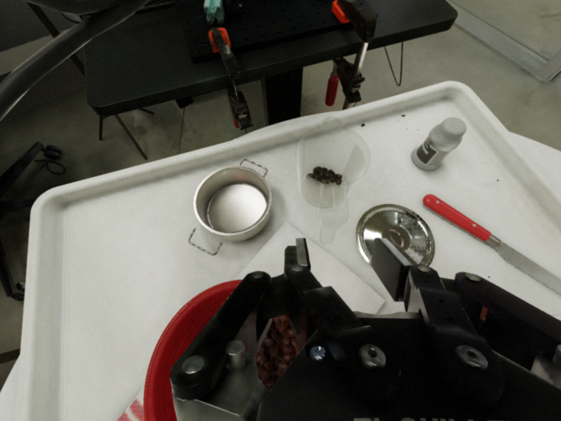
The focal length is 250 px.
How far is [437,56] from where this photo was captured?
153.6 centimetres

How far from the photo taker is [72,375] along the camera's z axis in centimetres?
26.9

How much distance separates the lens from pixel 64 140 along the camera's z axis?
1322 millimetres

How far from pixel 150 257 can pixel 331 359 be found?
0.994ft

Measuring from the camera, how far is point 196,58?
0.372m

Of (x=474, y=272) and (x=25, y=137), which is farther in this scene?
(x=25, y=137)

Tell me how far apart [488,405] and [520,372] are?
0.020 meters

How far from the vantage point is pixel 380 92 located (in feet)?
4.669

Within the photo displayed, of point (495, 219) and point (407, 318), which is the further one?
point (495, 219)

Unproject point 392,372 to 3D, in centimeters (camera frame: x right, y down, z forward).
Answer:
(2.7, 3.9, 6.2)

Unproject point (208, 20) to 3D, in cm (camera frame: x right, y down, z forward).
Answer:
(-11.2, -29.4, 39.1)

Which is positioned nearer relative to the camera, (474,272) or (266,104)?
(474,272)

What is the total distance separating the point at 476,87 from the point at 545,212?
4.948 feet

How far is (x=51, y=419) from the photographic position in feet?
0.818

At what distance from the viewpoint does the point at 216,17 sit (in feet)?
1.271

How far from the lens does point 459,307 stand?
0.087m

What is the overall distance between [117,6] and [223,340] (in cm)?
12.3
